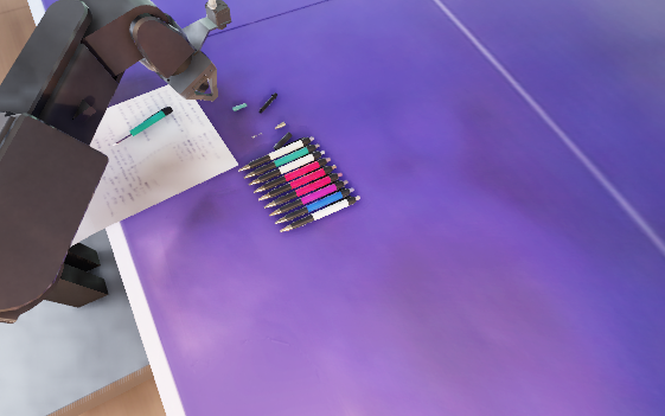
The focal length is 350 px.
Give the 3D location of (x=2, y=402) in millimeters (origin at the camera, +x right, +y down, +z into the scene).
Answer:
(-824, 485, 897)

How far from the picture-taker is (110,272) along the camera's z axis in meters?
1.038

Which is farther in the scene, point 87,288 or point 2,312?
point 87,288

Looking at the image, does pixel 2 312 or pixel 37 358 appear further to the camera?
pixel 37 358

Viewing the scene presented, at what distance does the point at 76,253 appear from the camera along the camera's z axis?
94.8 cm

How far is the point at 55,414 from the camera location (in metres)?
0.915

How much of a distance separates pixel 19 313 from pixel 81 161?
0.485 ft

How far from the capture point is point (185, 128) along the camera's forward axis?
2.042ft

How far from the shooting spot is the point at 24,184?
0.314m

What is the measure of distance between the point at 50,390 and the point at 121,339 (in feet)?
0.619

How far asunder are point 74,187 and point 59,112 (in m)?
0.081

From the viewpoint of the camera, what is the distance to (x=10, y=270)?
0.305 m

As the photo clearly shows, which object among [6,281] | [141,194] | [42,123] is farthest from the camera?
[141,194]

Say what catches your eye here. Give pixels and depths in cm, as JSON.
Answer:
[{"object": "purple pen", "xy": [328, 190], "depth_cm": 57.4}, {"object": "green pen barrel", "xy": [148, 121], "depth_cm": 61.2}, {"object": "pink pen", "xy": [300, 171], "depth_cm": 58.6}]

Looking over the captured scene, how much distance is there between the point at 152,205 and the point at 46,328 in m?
0.718

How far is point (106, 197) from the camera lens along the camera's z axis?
56.4 centimetres

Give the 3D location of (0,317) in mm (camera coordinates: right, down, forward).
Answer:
(-290, 95, 315)

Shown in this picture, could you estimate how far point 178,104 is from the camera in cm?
64.3
